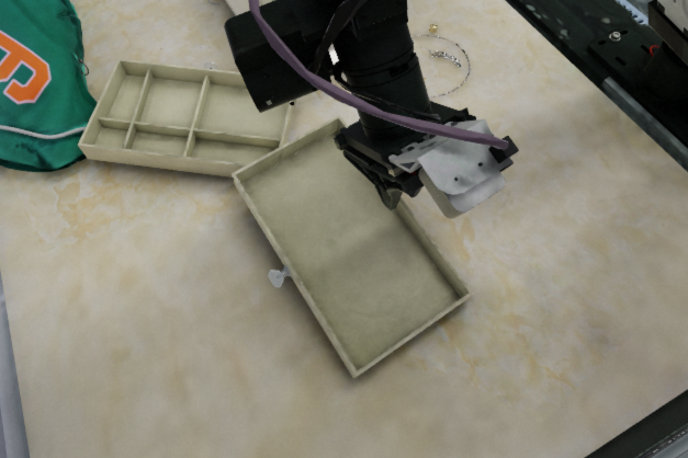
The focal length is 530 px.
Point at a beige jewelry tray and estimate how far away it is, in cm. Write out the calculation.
Location: (330, 221)
Edges: (270, 152), (410, 338)
Apparent size = √((410 − 270)² + (338 − 152)²) = 233 px
Physical size ≈ 23.2 cm
Depth = focal length × physical size ÷ apparent size = 530 × 23.2 ÷ 233 = 52.8 cm
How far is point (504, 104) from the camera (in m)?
0.64
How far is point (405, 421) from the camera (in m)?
0.46
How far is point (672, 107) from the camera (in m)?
0.61
